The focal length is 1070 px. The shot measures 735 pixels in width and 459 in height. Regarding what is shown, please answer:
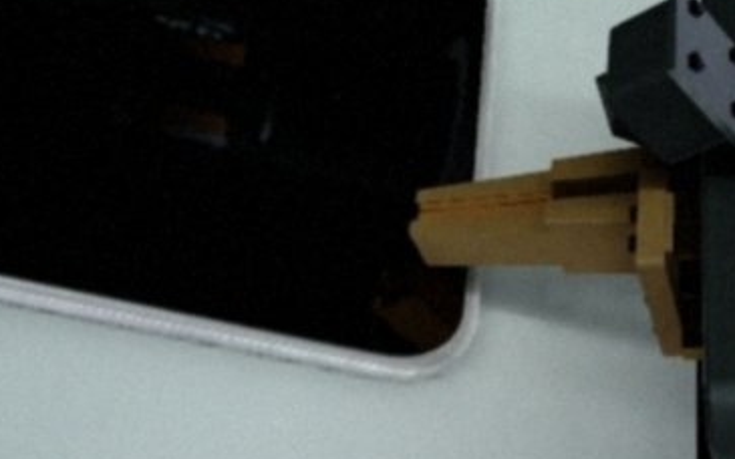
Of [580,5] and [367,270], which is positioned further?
[580,5]

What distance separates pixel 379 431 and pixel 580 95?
0.459 feet

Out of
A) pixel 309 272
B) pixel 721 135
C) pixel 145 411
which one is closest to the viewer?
pixel 721 135

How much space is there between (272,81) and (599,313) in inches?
4.46

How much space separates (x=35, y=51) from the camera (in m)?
0.295

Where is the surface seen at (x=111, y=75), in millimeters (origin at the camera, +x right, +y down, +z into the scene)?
(-69, -42, 296)

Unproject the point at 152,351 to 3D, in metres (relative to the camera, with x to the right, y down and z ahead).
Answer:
(-0.051, 0.029, 0.261)

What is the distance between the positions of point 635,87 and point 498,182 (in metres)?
0.065

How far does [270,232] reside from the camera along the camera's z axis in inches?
10.96

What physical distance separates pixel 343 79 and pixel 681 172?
0.117m

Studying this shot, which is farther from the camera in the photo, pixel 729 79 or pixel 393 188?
pixel 393 188

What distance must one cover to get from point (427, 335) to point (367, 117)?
7.1cm

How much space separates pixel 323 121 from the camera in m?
0.303

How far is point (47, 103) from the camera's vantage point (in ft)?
0.938

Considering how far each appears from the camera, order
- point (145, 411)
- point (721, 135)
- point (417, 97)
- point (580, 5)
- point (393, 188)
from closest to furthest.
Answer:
point (721, 135) < point (145, 411) < point (393, 188) < point (417, 97) < point (580, 5)

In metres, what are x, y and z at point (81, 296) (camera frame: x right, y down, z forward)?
(-0.066, 0.015, 0.257)

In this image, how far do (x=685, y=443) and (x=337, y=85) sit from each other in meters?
0.139

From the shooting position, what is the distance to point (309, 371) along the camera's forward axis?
0.874 feet

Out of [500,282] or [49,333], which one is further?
[500,282]

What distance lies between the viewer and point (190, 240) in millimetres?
272

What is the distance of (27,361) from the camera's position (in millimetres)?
253

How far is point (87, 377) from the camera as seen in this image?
9.98 inches

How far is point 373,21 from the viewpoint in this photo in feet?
1.086
